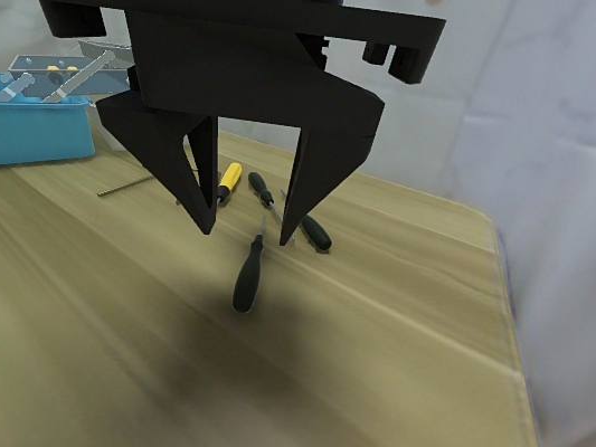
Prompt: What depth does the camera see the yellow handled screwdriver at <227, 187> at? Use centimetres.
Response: About 26.8 centimeters.

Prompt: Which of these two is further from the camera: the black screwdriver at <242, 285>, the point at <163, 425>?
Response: The black screwdriver at <242, 285>.

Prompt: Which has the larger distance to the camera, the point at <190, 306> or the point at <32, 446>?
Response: The point at <190, 306>.

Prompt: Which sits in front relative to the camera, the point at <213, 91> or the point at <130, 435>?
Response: The point at <213, 91>.

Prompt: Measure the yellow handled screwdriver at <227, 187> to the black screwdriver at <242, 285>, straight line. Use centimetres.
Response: About 14.4 centimeters.

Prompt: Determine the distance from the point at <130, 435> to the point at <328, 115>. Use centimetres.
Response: About 14.7 centimeters.

